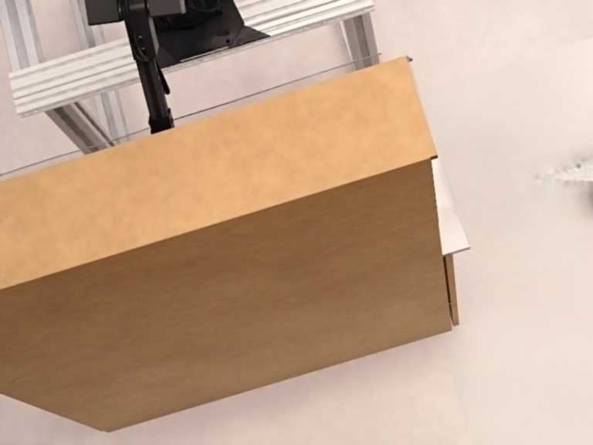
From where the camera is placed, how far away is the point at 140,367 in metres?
1.809

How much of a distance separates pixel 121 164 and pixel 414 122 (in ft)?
0.968

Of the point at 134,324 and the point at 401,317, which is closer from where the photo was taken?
the point at 134,324

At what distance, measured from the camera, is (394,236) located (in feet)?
4.986

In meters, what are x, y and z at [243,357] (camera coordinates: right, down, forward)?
(-0.078, 0.198, 1.933)

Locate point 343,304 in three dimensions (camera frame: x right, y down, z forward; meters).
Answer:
(0.064, 0.110, 1.779)

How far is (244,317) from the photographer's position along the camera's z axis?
1699mm

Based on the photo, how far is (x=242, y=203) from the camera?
129.1cm

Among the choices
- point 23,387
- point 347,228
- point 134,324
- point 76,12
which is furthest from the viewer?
point 76,12

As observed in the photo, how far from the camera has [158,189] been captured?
1306mm

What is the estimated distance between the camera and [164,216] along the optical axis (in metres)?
1.298

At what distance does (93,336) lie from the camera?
1.578 m

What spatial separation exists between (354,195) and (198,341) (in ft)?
1.646

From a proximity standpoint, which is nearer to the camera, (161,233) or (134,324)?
(161,233)

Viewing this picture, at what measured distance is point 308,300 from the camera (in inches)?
66.99

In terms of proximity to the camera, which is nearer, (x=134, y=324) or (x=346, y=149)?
(x=346, y=149)

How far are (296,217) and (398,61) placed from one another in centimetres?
18.8

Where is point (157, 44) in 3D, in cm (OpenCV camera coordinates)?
(-15.2, -19.4, 143.3)

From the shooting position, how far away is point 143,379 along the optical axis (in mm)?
1891

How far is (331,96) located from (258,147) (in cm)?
8.9

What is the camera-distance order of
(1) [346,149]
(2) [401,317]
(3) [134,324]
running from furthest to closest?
(2) [401,317], (3) [134,324], (1) [346,149]

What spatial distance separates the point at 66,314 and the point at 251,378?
0.694 metres

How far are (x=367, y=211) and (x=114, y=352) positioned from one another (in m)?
0.463
